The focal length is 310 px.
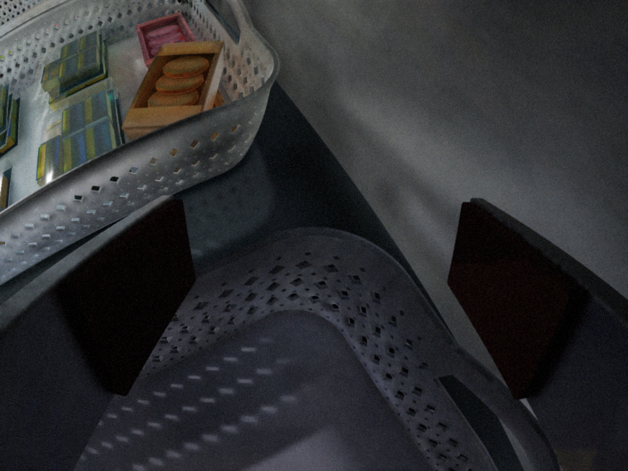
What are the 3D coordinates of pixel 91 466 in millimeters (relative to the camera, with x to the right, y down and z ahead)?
(-127, 132, 110)

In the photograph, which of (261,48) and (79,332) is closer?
(79,332)

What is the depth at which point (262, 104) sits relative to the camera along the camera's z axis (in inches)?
6.29

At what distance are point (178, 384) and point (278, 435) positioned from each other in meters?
0.059

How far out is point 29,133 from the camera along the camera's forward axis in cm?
19.0

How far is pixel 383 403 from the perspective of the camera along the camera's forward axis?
0.152m

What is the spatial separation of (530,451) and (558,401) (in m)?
0.091

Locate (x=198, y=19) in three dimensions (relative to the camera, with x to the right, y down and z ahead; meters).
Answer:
(-0.113, -0.211, 0.240)

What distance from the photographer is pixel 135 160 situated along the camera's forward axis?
0.430 ft

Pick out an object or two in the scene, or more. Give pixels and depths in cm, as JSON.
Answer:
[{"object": "eraser packet", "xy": [60, 61], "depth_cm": 18.5}]

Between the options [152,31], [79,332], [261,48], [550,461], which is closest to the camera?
[79,332]

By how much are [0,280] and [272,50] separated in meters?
0.234

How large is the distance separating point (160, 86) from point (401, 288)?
18.5 cm

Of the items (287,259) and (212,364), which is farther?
(212,364)

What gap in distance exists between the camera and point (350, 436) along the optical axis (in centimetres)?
14.3

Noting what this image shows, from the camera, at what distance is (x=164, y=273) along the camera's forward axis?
6.2 cm

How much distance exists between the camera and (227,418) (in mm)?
139

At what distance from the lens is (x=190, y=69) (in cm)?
17.8
